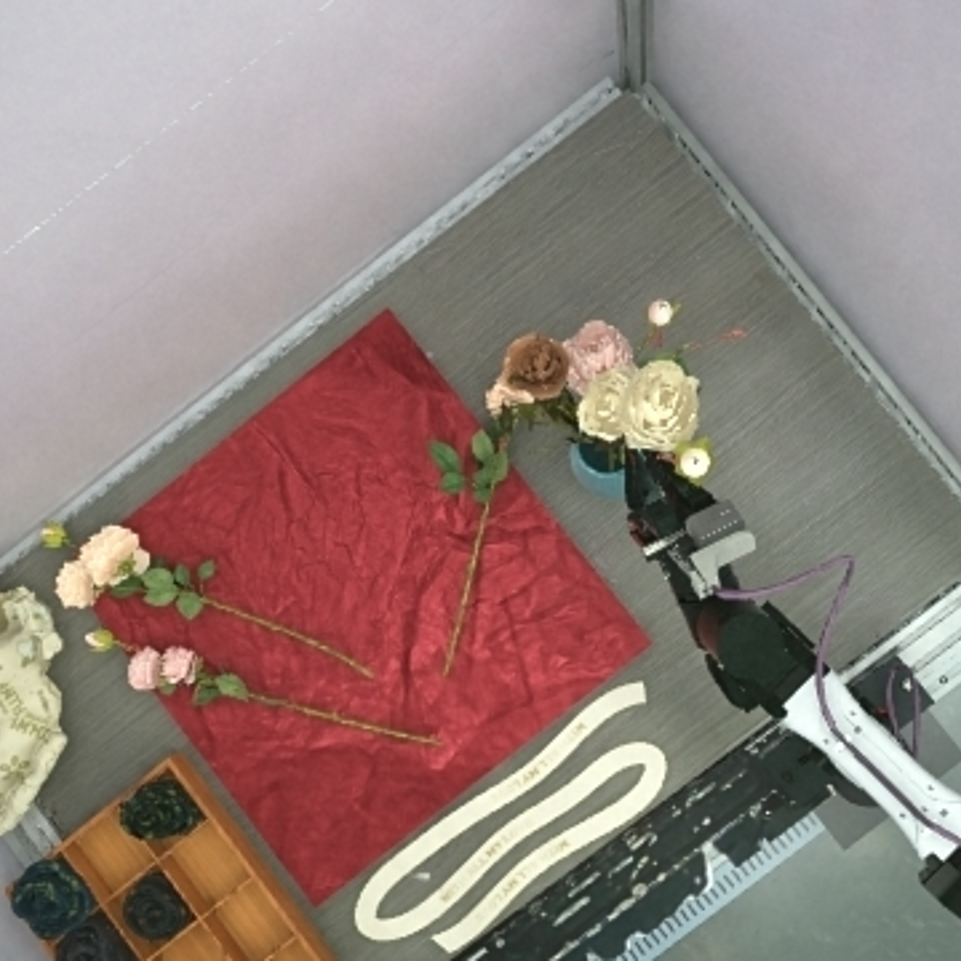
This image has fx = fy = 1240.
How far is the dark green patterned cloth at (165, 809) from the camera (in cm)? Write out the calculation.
Real size ≈ 8.7 cm
Endpoints: (131, 835), (188, 792)
Size in the image = √((188 − 131)² + (835 − 792)²) = 71 px
Depth = focal length × real size ÷ size in the image = 1240 × 8.7 ÷ 71 = 151.9 cm
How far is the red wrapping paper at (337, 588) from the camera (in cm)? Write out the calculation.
Real size ≈ 52.0 cm
Endpoints: (221, 441), (484, 776)
Size in the image = √((484 − 221)² + (776 − 441)²) = 426 px
Depth = focal length × real size ÷ size in the image = 1240 × 52.0 ÷ 426 = 151.4 cm
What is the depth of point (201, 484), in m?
1.535
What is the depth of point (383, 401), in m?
1.522
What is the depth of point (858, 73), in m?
0.982
